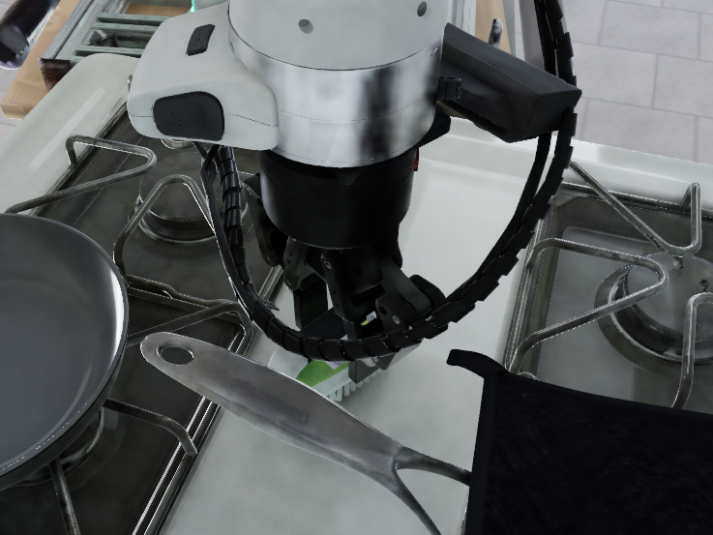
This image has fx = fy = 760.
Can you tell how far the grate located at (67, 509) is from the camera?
about 40.2 centimeters
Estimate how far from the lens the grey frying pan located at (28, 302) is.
about 49.7 centimeters
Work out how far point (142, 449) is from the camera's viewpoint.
about 49.1 centimeters
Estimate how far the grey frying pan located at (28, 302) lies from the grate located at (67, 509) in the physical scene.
about 15.7 centimeters
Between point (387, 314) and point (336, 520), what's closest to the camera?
point (387, 314)
